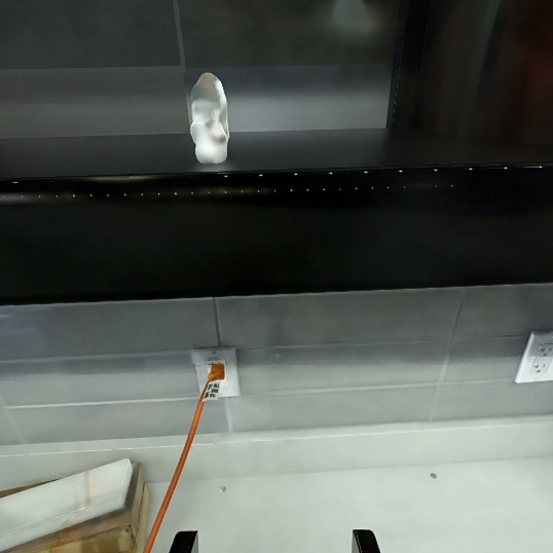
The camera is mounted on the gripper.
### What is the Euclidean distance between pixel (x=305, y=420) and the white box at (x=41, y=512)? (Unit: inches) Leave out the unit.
17.9

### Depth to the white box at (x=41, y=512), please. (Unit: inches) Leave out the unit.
20.8

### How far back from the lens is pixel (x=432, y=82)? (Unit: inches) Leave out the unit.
14.0

